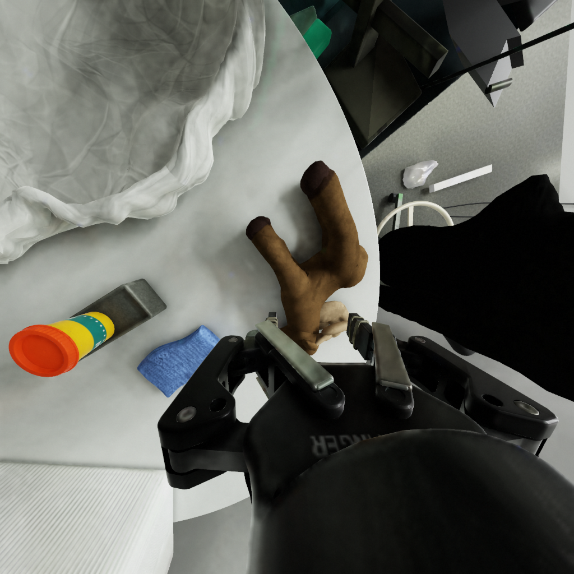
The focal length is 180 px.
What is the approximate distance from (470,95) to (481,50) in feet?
5.29

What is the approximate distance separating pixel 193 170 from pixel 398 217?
1316mm

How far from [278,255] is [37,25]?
0.30 metres

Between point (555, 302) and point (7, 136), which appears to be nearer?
point (7, 136)

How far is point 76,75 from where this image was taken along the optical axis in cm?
17.7

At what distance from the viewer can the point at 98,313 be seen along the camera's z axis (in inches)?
8.17

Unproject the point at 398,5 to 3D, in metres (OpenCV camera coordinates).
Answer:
(0.129, -0.324, 0.208)

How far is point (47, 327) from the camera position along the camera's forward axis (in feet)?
0.53

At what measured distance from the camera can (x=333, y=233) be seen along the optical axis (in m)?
0.17

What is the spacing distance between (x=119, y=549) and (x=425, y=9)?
0.77 meters

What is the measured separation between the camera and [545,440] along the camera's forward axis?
67mm

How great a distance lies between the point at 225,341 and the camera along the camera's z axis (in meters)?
0.11

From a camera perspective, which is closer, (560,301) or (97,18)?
(97,18)

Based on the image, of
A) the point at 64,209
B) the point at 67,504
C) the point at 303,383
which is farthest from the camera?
the point at 67,504

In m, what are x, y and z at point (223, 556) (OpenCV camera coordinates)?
(-0.158, 0.678, 0.454)

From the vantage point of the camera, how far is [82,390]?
27.4 centimetres

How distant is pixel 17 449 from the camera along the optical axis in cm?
29.8
